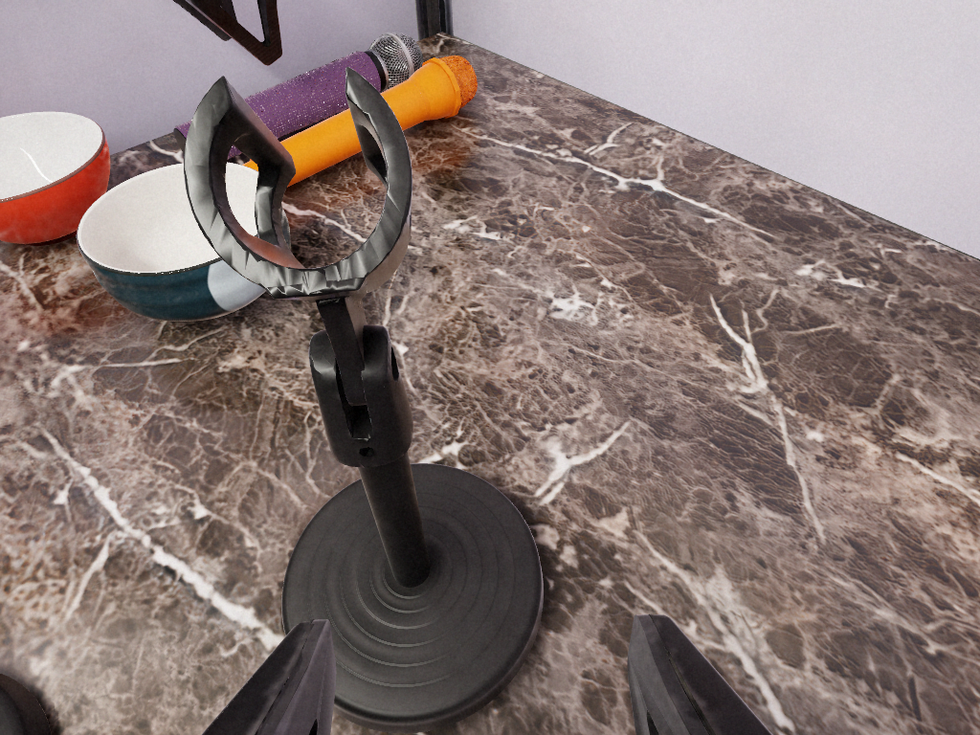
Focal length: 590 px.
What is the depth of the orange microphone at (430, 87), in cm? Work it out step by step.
Actual span ≈ 4.9 cm
Endpoints: (419, 67), (448, 117)
Span in the image = √((448 − 419)² + (117 − 67)²) = 58 px
Distance from the camera = focal length × actual span ÷ span in the image = 590 × 4.9 ÷ 58 = 49.8 cm
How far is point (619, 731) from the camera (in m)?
0.229
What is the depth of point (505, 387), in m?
0.339
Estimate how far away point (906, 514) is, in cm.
28.9
